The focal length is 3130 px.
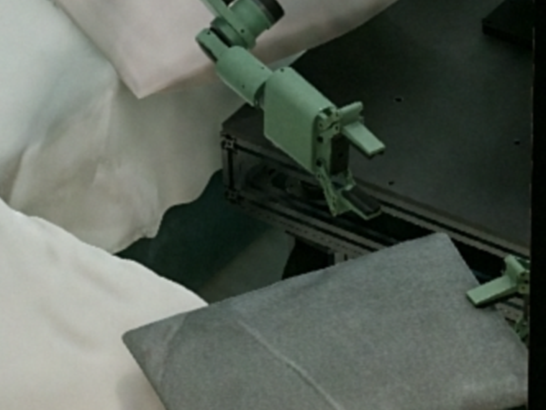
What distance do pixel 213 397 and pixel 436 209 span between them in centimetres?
75.9

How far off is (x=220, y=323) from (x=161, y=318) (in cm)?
13.3

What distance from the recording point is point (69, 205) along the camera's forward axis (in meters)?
4.122

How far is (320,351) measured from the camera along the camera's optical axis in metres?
3.375

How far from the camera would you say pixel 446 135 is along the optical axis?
4.155m

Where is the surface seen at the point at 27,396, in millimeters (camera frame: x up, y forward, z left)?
(-213, 3491, 275)

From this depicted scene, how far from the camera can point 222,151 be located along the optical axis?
4.219 m

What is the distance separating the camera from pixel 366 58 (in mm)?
4305

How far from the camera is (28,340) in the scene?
3542mm

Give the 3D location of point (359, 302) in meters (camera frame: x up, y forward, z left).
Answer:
(-0.107, 3.437, -0.096)

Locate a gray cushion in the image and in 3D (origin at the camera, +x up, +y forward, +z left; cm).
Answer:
(327, 405), at (-21.3, 331.9, -5.7)

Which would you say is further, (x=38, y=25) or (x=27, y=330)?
(x=38, y=25)

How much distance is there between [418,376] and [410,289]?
143mm

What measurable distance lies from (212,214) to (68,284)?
0.846 meters

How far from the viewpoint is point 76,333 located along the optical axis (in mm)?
3544

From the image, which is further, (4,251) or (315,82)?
(315,82)

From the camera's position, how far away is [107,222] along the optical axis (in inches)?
165.40
